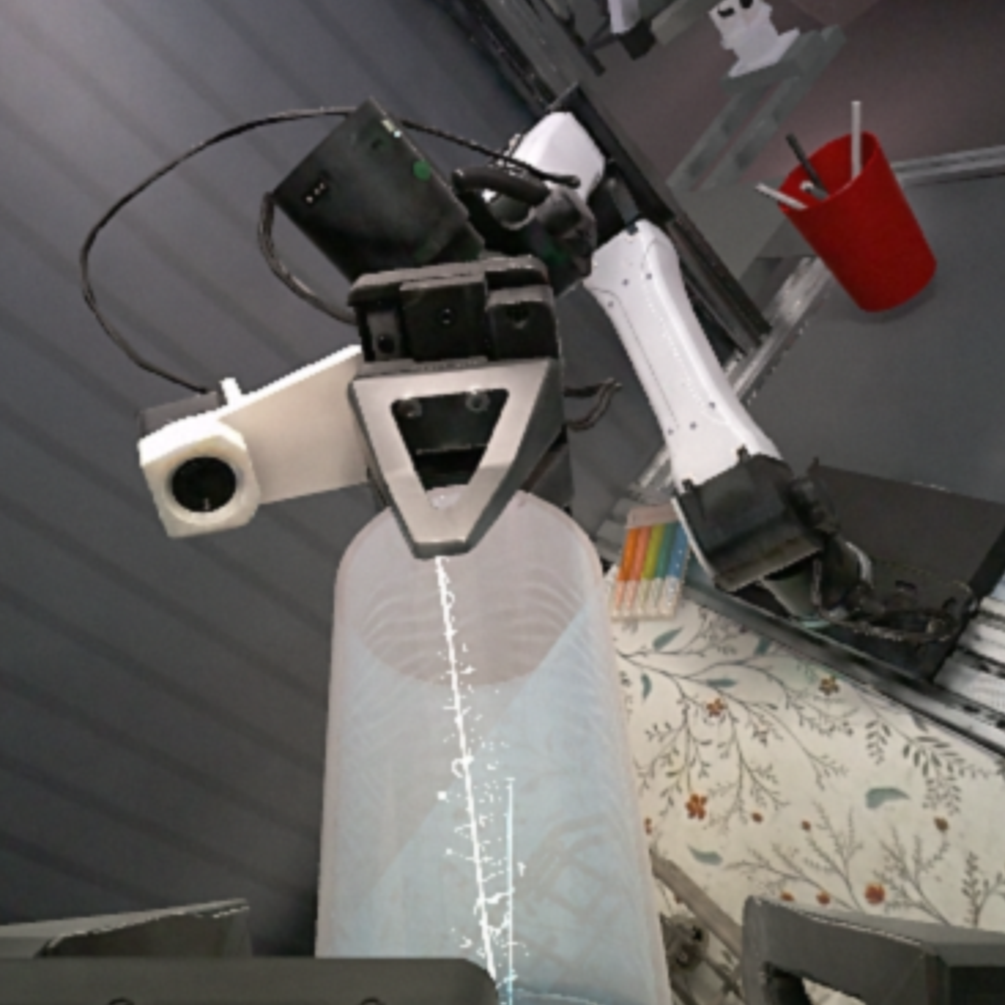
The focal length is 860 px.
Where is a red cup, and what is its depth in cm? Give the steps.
Pixel: (877, 225)
Edge pixels: (816, 151), (894, 306)
Apparent size = √((894 - 816)² + (306 - 151)²) = 174 px
Physical size ≈ 16.3 cm
Depth = focal length × physical size / apparent size = 860 × 16.3 / 174 = 80.6 cm
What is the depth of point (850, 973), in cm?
11.3
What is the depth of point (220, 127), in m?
0.668
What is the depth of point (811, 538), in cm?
54.5
